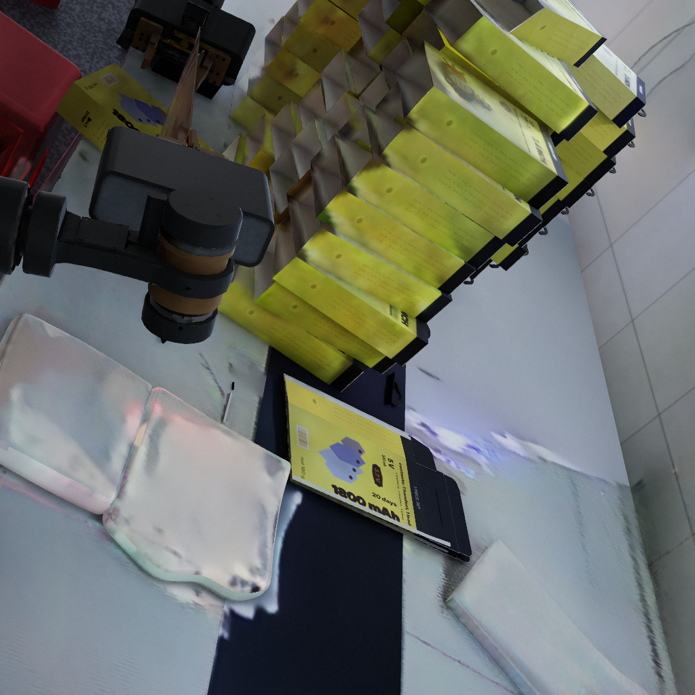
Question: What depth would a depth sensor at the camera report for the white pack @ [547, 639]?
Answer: About 118.6 cm

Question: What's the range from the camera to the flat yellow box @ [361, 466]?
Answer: About 117.2 cm

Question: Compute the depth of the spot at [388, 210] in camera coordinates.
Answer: About 111.3 cm

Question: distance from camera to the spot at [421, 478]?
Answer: About 123.4 cm

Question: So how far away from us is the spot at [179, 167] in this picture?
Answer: About 88.0 cm

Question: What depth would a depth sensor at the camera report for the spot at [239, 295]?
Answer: About 119.8 cm

